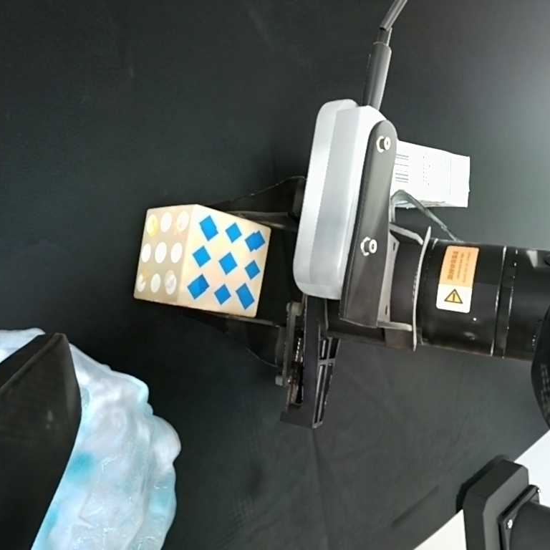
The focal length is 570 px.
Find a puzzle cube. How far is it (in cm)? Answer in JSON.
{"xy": [200, 240], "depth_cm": 31.4}
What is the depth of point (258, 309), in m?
0.42
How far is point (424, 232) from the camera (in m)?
0.28
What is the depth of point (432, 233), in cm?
55.1
